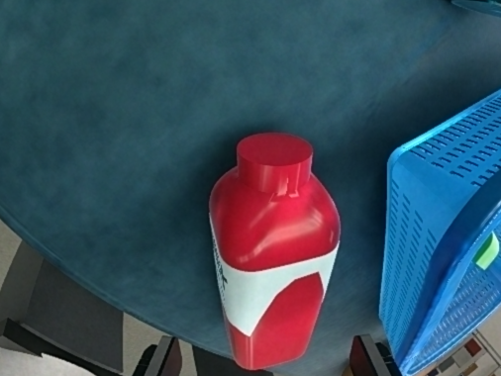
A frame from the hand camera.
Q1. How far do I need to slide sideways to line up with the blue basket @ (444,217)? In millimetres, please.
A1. right: 92

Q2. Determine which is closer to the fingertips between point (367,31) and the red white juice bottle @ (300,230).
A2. red white juice bottle @ (300,230)

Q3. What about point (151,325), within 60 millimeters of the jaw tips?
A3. no

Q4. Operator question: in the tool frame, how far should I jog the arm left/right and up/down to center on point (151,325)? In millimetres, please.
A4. left: 99 / down: 68

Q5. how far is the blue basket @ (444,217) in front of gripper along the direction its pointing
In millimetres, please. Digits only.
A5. 12

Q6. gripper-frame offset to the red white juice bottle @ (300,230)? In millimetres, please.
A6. right: 14 / up: 62 / forward: 6

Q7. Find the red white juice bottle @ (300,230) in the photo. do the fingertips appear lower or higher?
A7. lower

